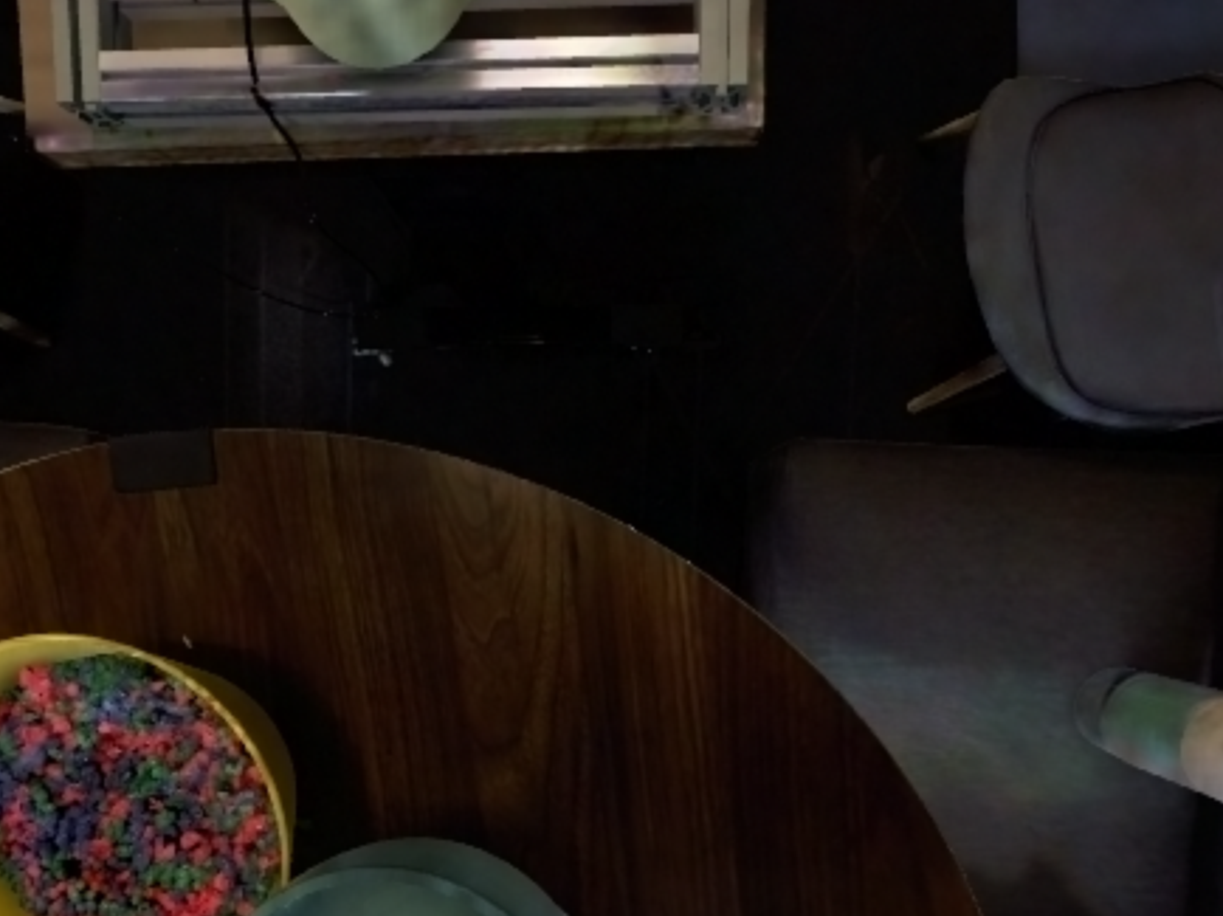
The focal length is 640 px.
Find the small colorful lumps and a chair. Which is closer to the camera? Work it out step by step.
Small colorful lumps: pixel (116, 689), depth ≈ 27.5 cm
Chair: pixel (1215, 156), depth ≈ 82.6 cm
Compare the depths: 27.5 < 82.6
Closer: small colorful lumps
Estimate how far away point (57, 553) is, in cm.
31.4
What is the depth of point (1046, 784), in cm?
102.4
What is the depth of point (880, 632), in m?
1.020
